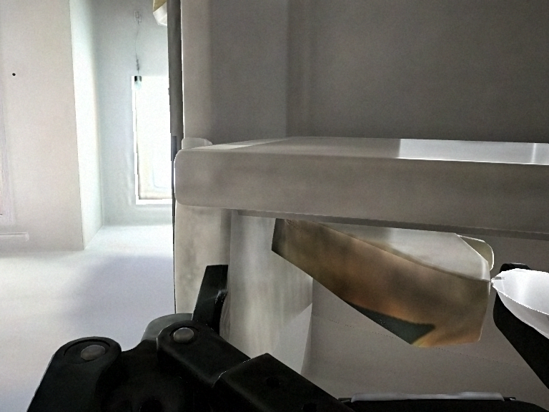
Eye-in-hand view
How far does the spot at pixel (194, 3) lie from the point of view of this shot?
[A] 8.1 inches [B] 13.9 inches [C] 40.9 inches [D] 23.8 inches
A
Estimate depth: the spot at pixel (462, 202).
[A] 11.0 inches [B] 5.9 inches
B
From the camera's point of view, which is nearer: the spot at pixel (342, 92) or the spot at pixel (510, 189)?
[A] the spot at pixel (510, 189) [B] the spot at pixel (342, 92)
A
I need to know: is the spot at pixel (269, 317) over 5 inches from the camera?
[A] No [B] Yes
B
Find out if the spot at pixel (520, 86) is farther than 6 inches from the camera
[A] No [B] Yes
B
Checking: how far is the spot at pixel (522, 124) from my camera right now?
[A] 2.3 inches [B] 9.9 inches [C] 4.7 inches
B
